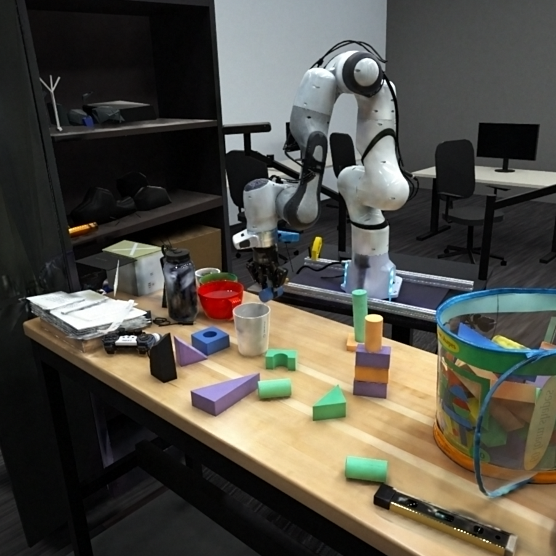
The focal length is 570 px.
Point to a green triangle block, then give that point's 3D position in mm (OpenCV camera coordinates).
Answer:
(330, 403), at (113, 267, 1201)

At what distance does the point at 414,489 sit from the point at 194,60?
6.732ft

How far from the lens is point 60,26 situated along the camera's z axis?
7.578 ft

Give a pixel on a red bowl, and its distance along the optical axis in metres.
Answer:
(221,305), 1.662 metres

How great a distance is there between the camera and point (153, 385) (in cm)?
136.0

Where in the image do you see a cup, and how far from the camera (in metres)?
(248, 328), 1.437 metres

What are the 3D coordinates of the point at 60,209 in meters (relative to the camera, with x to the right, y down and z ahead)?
(-0.778, -0.247, 2.027)

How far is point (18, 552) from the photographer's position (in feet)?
7.314

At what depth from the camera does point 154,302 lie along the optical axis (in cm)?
184.1

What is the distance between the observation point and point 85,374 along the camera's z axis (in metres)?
1.541

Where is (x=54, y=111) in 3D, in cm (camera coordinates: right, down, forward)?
(-80.2, -59.9, 203.0)

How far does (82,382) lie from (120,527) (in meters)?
1.057

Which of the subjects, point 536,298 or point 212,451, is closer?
point 536,298

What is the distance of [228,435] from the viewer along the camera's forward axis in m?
1.172

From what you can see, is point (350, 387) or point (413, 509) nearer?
point (413, 509)

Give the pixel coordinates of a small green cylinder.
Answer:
(364, 470)

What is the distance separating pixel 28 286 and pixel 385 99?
134.0 centimetres

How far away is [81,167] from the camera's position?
2503 mm

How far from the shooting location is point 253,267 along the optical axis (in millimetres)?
1681

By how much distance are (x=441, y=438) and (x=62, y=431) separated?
1.277 meters

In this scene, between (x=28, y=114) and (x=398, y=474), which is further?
(x=28, y=114)

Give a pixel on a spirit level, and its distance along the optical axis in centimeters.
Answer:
(431, 517), 92.1 centimeters
